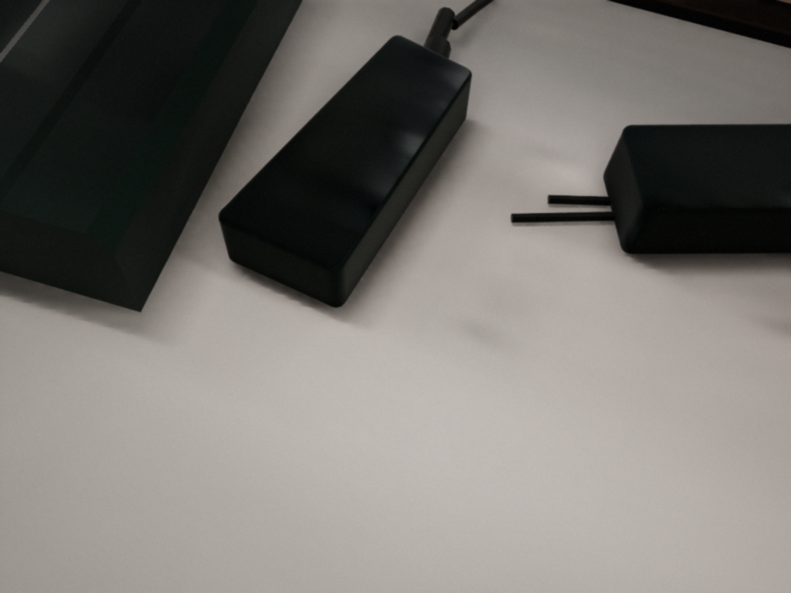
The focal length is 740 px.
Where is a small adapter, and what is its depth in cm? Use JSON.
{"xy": [741, 206], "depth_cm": 27.0}
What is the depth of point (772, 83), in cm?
35.2
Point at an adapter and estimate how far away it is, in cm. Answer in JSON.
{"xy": [317, 238], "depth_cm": 26.0}
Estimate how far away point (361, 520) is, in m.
0.232
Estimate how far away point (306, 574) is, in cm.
22.2
